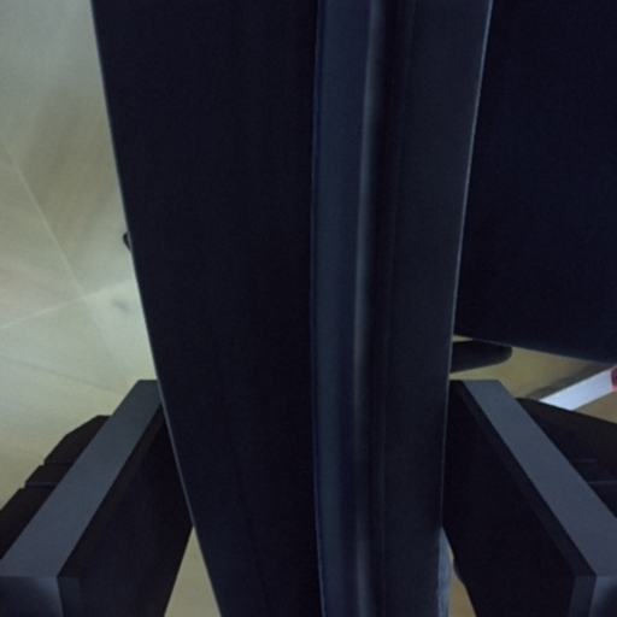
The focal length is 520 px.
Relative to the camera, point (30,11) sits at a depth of 70 cm.
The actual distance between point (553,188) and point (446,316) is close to 43 cm.
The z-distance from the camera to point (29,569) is 4 cm.
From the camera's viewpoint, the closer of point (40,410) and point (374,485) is point (374,485).
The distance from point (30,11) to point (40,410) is 60 cm.
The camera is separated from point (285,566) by 6 cm.
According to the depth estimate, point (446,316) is 6 cm from the camera.
